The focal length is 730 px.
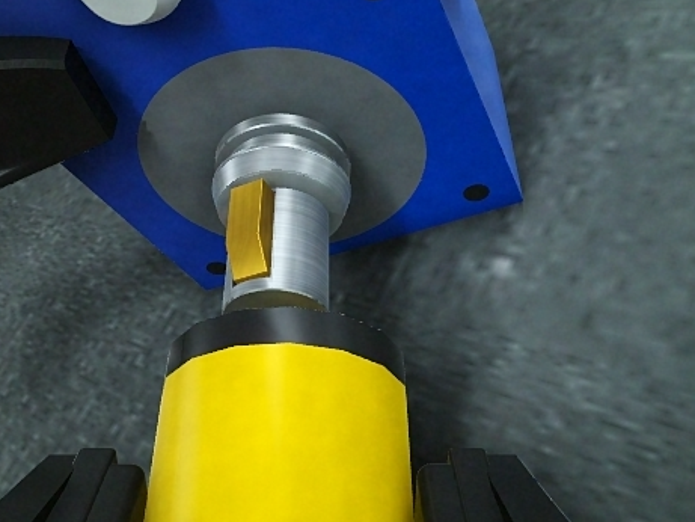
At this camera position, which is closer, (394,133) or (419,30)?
(419,30)

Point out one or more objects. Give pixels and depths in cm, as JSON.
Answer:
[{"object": "key", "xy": [255, 264], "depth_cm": 13.0}]

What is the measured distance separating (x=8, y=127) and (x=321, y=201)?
2.41 inches

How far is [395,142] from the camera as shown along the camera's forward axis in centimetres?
15.4

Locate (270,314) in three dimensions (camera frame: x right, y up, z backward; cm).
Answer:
(-1.2, -0.8, -11.4)

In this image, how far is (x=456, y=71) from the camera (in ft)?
0.455

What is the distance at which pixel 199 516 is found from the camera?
0.320ft

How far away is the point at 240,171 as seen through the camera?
0.466 ft

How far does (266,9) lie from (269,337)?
5.7 cm

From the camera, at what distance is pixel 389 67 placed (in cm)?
13.7

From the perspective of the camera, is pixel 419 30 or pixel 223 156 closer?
pixel 419 30

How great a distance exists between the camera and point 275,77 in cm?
13.9

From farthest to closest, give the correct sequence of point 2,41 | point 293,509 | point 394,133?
point 394,133 → point 2,41 → point 293,509

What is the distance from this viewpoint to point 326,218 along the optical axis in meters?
0.146

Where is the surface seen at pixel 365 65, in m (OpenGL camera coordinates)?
(0.003, 0.037, -0.137)

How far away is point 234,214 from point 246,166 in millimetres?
12

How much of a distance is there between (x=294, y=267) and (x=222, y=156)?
35 millimetres

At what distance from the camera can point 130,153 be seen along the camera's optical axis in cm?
15.5
